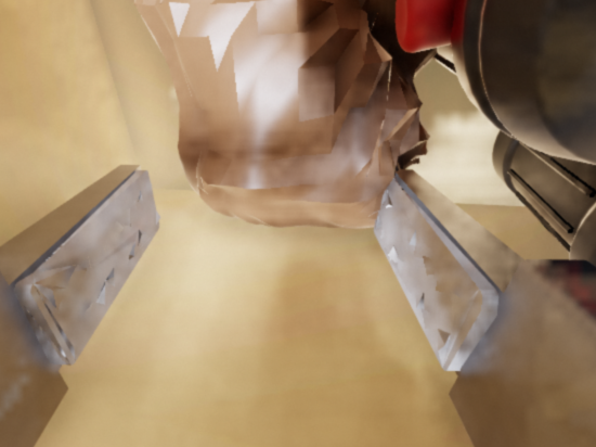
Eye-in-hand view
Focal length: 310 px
<question>The surface at 450,129 within 3 centimetres of the fingers' ends? True or false?</question>
<answer>false</answer>
<question>From the wrist camera view, is the surface at 78,46 on the gripper's left side? True or false?</question>
<answer>true</answer>
<question>i need the depth for the surface at 512,152
(in cm)</question>
<answer>8 centimetres</answer>
<question>Looking at the image, how far left or right of the fingertips is the surface at 512,152? (in cm)</question>
<answer>right 6 centimetres</answer>
<question>The surface at 78,46 is how far from the camera? (in cm)</question>
<answer>7 centimetres</answer>
